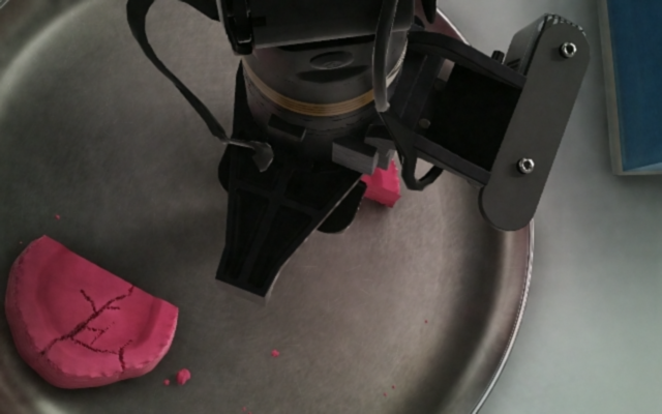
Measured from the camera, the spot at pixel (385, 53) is 502 millimeters away.
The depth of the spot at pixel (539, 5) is 785 millimeters.
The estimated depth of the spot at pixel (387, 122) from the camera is 588 millimeters.
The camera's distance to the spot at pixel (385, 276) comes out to 747 millimeters.
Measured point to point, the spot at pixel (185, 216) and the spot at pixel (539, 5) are 189 millimeters apart.
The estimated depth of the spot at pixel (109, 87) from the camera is 735 millimeters.
